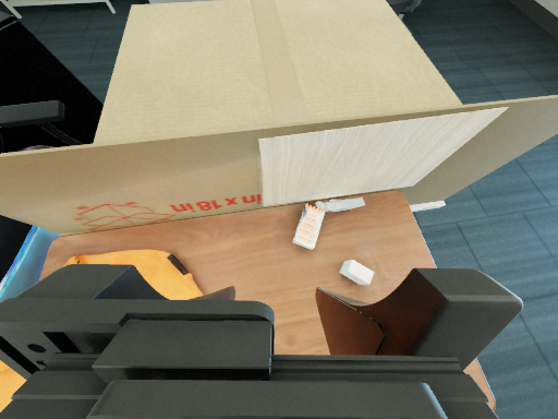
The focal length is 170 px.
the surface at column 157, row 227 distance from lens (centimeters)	31.3
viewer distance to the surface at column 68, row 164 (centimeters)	18.2
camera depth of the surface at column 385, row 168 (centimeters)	28.1
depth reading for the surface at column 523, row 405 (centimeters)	83.2
